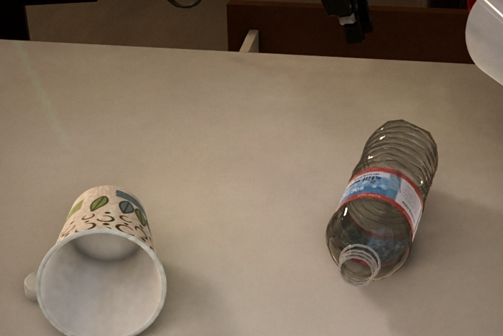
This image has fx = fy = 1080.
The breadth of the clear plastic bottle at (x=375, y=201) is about 6.1 centimeters.
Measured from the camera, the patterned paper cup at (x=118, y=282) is 81.6 centimeters away.
